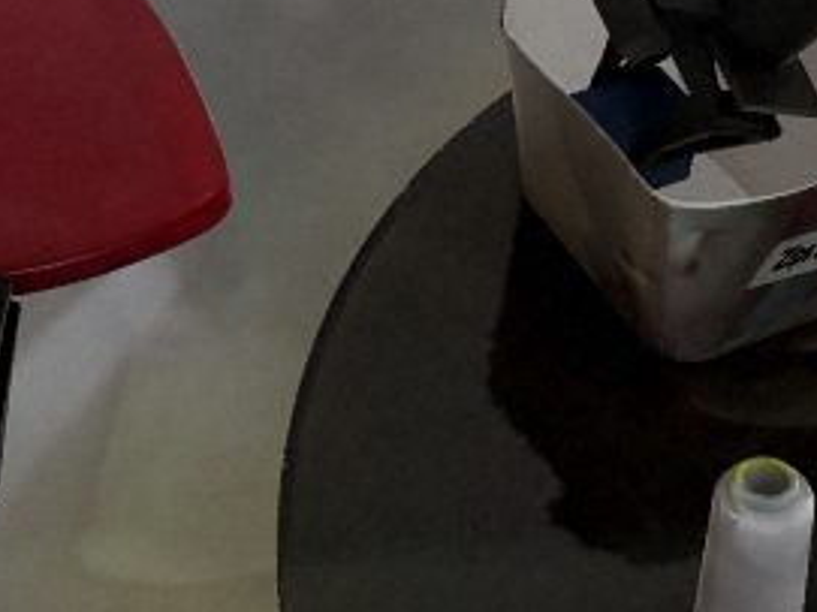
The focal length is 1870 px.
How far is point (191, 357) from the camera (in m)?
1.44
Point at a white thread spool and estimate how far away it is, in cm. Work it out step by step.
Position in the image: (764, 574)
Opposite edges: (699, 575), (804, 587)
Size in pixels = √((804 - 699)² + (587 - 575)²) = 106 px
Physical size ≈ 4.1 cm
Distance = focal length × physical size / size in pixels = 1870 × 4.1 / 106 = 72.3 cm
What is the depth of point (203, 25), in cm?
125.4
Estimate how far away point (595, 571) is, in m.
0.84
